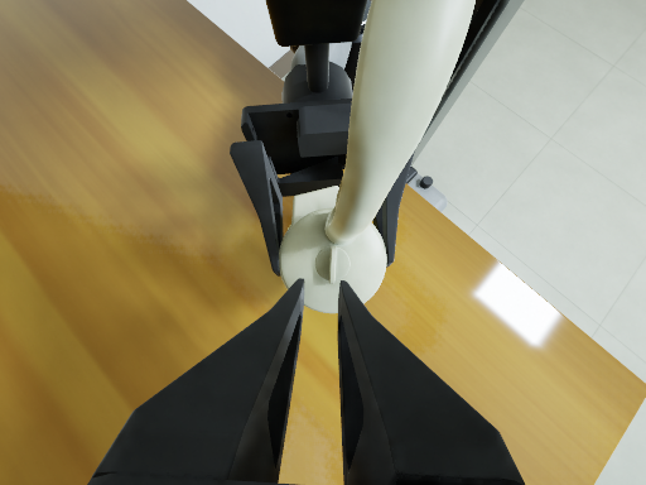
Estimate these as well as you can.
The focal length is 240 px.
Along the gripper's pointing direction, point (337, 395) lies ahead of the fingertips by 35 millimetres.
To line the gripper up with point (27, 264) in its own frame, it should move 319 millimetres to the left and 76 millimetres down.
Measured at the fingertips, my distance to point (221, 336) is 179 millimetres.
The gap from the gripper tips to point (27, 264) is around 347 millimetres.
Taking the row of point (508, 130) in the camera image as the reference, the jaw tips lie below it.
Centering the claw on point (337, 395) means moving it 13 millimetres to the right and 167 millimetres down.
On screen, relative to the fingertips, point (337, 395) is lower.
